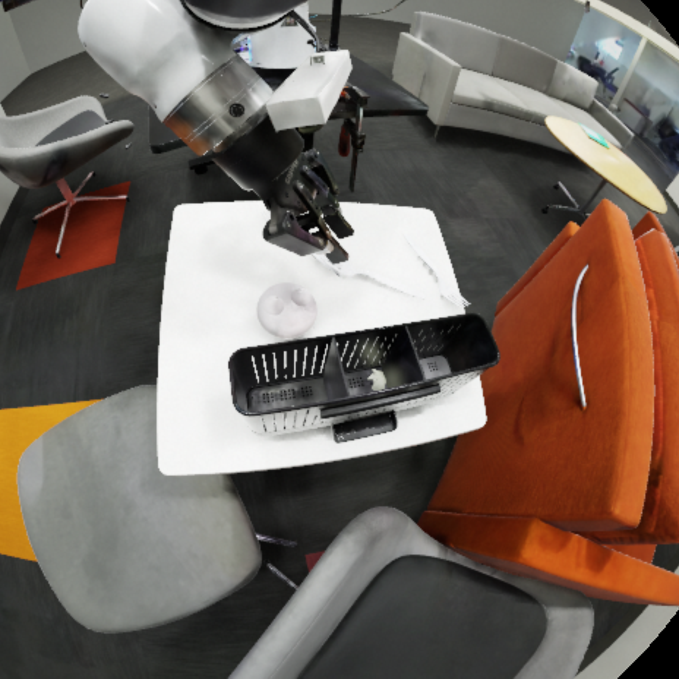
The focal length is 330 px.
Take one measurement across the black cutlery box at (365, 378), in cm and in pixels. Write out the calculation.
True size ≈ 7.5 cm
Edge pixels: (358, 330), (371, 412)
Size in pixels = √((371 - 358)² + (412 - 330)²) = 83 px
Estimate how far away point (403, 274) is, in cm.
46.5
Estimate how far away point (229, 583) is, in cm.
47.4
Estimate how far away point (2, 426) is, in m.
0.938
